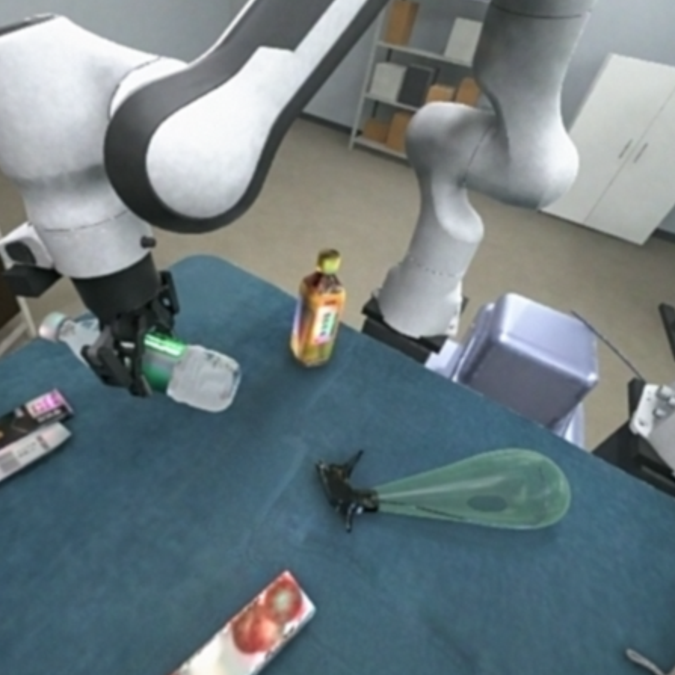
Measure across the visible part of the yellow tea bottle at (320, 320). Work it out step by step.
Real size: about 7.1 cm
Endpoints: (294, 316), (337, 323)
Apparent size = sqrt((337 - 294)^2 + (323 - 316)^2) = 44 px
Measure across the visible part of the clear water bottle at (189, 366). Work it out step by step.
Real size: about 6.4 cm
Endpoints: (178, 401), (196, 346)
Apparent size = sqrt((196 - 178)^2 + (401 - 346)^2) = 58 px
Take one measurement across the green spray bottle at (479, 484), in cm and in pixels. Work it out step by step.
Real size: about 19.5 cm
Endpoints: (405, 478), (570, 492)
Apparent size = sqrt((570 - 405)^2 + (492 - 478)^2) = 166 px
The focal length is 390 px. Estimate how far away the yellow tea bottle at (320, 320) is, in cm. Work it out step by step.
Distance from the camera = focal length * real size / apparent size = 390 * 7.1 / 44 = 62.9 cm
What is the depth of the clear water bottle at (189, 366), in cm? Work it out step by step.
Distance from the camera = focal length * real size / apparent size = 390 * 6.4 / 58 = 43.0 cm
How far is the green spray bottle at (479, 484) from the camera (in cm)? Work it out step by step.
Distance from the camera = focal length * real size / apparent size = 390 * 19.5 / 166 = 45.8 cm
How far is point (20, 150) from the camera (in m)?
0.267
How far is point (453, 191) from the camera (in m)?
0.625
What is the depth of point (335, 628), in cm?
40.2
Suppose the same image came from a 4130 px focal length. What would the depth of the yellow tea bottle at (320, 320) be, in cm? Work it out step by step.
Distance from the camera = focal length * real size / apparent size = 4130 * 7.1 / 44 = 666.4 cm
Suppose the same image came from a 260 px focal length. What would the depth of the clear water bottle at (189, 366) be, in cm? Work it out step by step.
Distance from the camera = focal length * real size / apparent size = 260 * 6.4 / 58 = 28.7 cm
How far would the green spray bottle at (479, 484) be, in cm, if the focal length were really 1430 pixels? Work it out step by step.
Distance from the camera = focal length * real size / apparent size = 1430 * 19.5 / 166 = 168.0 cm
